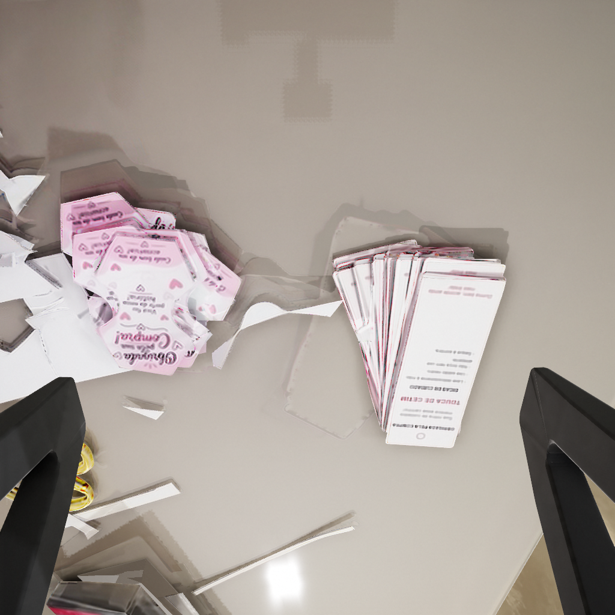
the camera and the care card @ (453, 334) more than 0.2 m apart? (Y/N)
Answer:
Y
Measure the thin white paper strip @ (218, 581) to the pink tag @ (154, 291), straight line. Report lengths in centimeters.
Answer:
27.3 cm
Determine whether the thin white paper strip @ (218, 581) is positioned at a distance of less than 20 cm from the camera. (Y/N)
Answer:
N
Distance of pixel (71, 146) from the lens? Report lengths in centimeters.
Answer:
29.5 cm
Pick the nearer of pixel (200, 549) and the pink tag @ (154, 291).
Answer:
The pink tag @ (154, 291)
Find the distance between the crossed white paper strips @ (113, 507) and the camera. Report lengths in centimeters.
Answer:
44.1 cm
